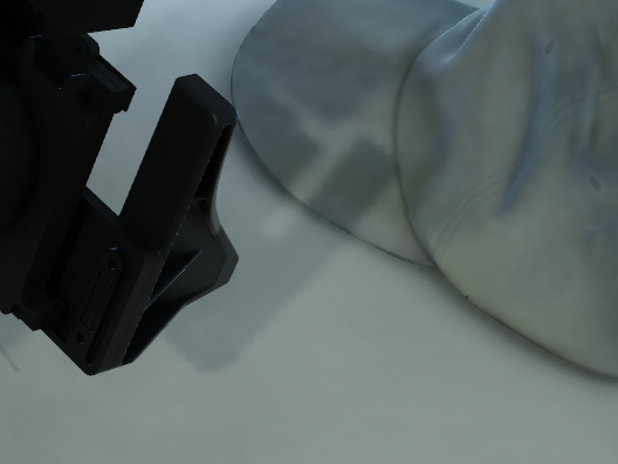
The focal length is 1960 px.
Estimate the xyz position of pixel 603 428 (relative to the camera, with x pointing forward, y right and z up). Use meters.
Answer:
(0.746, 0.112, -0.075)

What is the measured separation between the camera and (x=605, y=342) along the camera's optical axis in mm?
757

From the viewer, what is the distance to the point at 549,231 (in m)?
0.755

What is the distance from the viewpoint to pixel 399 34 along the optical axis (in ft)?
2.804

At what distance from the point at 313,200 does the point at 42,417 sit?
154 mm

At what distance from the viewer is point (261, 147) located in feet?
2.668

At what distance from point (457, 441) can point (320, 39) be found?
0.205 m

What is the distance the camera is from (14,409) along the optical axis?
0.716 meters

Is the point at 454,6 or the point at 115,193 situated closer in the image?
the point at 115,193

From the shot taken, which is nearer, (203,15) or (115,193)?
(115,193)

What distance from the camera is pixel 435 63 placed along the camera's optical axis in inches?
32.34

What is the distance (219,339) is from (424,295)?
87 millimetres

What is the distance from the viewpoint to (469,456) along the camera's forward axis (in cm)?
72.8

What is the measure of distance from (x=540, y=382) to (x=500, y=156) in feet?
0.300

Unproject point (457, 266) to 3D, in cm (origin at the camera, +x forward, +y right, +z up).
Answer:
(77.3, 5.8, -1.4)

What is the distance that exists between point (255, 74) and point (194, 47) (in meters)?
0.047

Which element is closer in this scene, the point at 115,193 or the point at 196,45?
the point at 115,193

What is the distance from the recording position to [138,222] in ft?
1.963

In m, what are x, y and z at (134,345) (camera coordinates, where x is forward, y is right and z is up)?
(0.631, -0.056, -0.036)

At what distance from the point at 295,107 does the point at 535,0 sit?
110 millimetres

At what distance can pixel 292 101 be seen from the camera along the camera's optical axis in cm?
82.3
